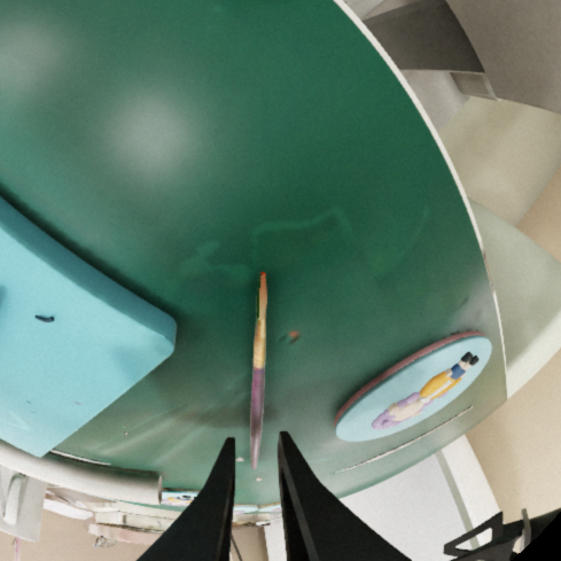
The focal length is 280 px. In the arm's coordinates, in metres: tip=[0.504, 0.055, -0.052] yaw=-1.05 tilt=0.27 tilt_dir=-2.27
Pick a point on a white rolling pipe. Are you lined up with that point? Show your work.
White rolling pipe: pixel (99, 478)
Spot straight below the gripper: (254, 427)
Gap right in the picture ≈ -0.113 m
Gap up in the picture ≈ -0.096 m
Picture right, in the arm's axes = (cos(yaw), sin(yaw)) = (cos(-1.05), sin(-1.05)) = (0.498, -0.867)
Picture up, in the arm's axes = (-sin(yaw), cos(yaw)) = (0.867, 0.498)
Move = gap right * picture right + gap up * picture up = -0.113 * (0.498, -0.867) + (-0.096) * (0.867, 0.498) = (-0.140, 0.050) m
Target = tip + move = (0.504, 0.055) + (-0.140, 0.050) = (0.364, 0.105) m
Length of the move = sqrt((-0.140)^2 + 0.050^2) = 0.149 m
Lined up (within 0.02 m)? 0.149 >= 0.02, so no
